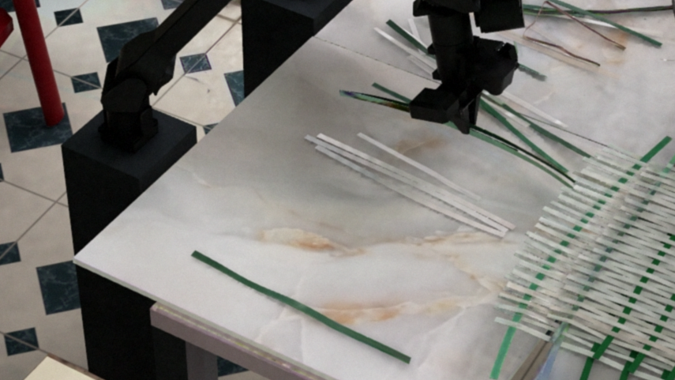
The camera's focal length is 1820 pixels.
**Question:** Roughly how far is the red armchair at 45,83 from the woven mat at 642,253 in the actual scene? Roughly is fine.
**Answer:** 5 ft

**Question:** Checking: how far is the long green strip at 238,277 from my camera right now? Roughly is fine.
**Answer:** 8 ft

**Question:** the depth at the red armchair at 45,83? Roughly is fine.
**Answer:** 11 ft

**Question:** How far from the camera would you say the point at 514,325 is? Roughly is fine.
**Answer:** 7 ft

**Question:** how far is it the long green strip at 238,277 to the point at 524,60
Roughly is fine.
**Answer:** 2 ft

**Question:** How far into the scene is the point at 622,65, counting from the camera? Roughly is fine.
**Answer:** 9 ft

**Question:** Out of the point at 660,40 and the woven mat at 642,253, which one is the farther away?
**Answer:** The point at 660,40

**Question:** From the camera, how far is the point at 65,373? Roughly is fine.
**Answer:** 8 ft

